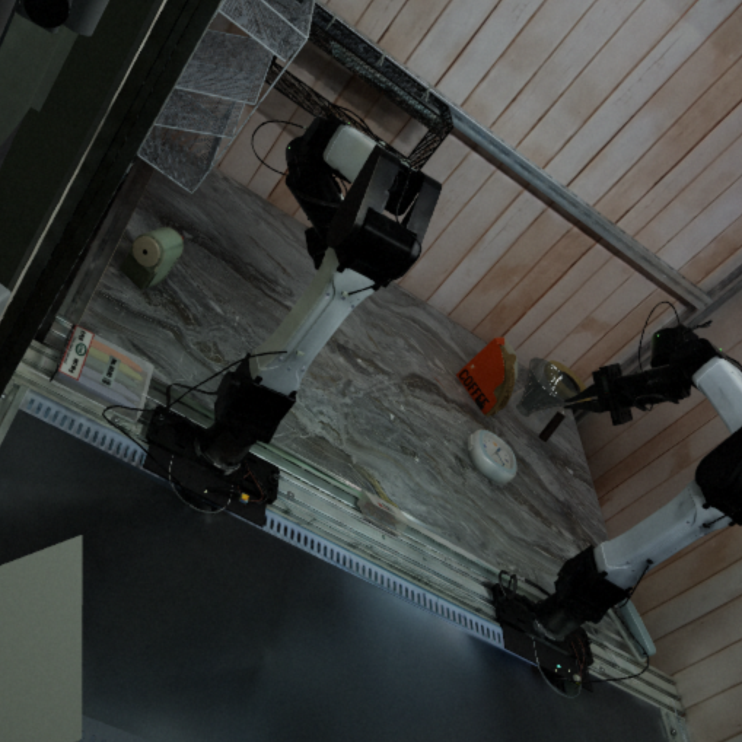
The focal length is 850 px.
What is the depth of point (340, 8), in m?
1.542
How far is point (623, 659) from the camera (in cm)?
143.5
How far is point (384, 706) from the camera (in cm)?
105.3
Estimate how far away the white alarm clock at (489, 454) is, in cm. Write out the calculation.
Physical size ≈ 10.8 cm
Edges: (470, 435), (513, 478)
Size in the image = √((513 - 470)² + (478 - 435)²) = 61 px
Distance = focal length · physical size / size in the image = 850 · 10.8 / 61 = 150.5 cm
